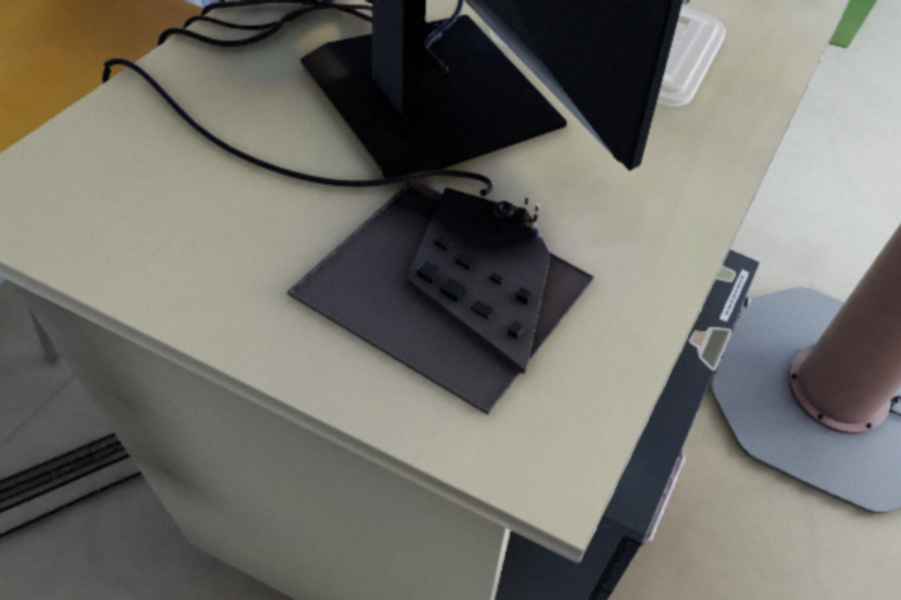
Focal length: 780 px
Q: From where the camera stands, is the dark grey square slab at pixel (x=359, y=297) or the black cables at pixel (x=176, y=30) closer?
A: the dark grey square slab
Q: The circuit board at pixel (x=483, y=266) width? Round it.
A: 0.11 m
